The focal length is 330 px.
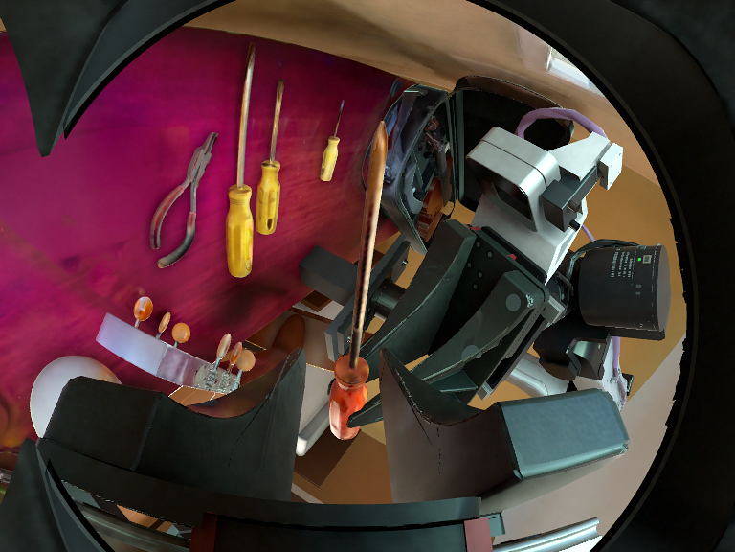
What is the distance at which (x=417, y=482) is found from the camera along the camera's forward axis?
72 millimetres

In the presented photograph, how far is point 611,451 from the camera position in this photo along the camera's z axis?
3.0 cm

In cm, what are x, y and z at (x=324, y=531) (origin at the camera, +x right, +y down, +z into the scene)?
(-0.4, 2.5, 2.6)

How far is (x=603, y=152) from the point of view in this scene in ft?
0.401

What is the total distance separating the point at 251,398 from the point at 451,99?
2.227ft

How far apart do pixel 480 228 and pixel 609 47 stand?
18.1 cm

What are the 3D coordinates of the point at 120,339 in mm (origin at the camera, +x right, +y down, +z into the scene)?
(-146, 37, 157)

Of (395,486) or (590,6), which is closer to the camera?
(590,6)

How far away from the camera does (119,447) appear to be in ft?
0.095

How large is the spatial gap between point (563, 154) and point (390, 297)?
1.288ft

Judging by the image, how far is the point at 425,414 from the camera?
0.071 metres

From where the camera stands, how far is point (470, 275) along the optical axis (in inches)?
7.29

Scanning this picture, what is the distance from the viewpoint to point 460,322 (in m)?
0.199

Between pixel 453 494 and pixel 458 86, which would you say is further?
pixel 458 86

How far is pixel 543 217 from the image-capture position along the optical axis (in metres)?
0.147

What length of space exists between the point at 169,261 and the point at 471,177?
969mm

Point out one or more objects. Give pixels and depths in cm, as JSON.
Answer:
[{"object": "medium yellow screwdriver", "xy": [268, 215], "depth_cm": 38.4}, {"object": "small pale yellow screwdriver", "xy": [333, 143], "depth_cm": 44.6}, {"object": "large yellow screwdriver", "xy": [238, 249], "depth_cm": 36.0}, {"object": "orange handled screwdriver", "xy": [351, 402], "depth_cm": 16.5}]

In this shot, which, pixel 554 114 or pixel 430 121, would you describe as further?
pixel 430 121
